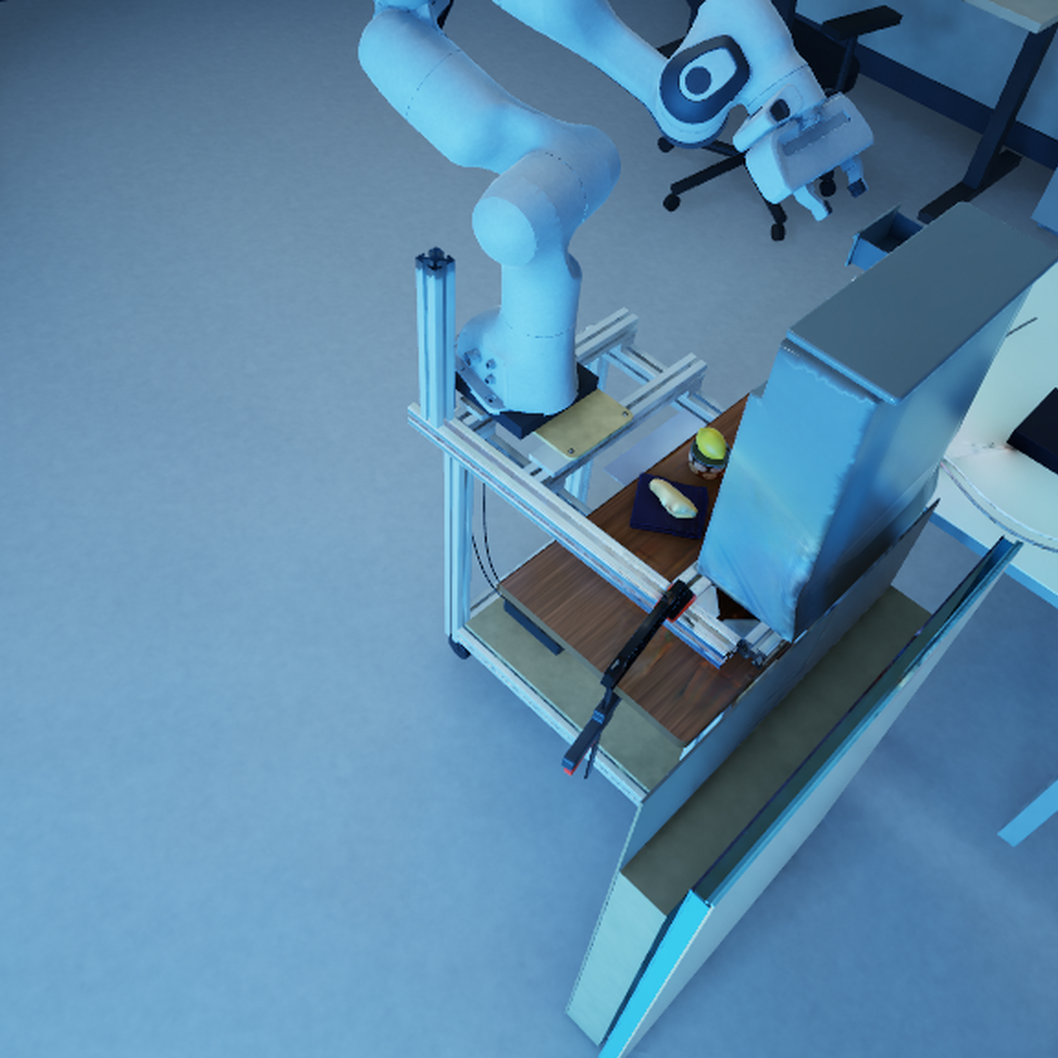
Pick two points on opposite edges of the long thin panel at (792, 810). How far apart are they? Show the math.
Real size ≈ 83.3 cm
Edges: (617, 1022), (1016, 540)
Apparent size = √((1016 - 617)² + (1022 - 540)²) = 626 px
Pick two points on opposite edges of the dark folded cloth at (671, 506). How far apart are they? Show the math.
Real size ≈ 11.3 cm
Edges: (633, 499), (706, 514)
Apparent size = √((706 - 633)² + (514 - 499)²) = 75 px
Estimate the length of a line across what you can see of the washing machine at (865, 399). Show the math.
Real size ≈ 57.9 cm
Edges: (751, 613), (970, 204)
Apparent size = √((970 - 751)² + (613 - 204)²) = 464 px
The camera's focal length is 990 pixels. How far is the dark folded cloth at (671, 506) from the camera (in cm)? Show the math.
Depth = focal length × real size / apparent size = 990 × 11.3 / 75 = 149.2 cm
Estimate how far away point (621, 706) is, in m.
1.974
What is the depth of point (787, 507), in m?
1.180
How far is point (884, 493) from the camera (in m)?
1.240
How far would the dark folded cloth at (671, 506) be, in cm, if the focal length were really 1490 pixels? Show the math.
Depth = focal length × real size / apparent size = 1490 × 11.3 / 75 = 224.5 cm
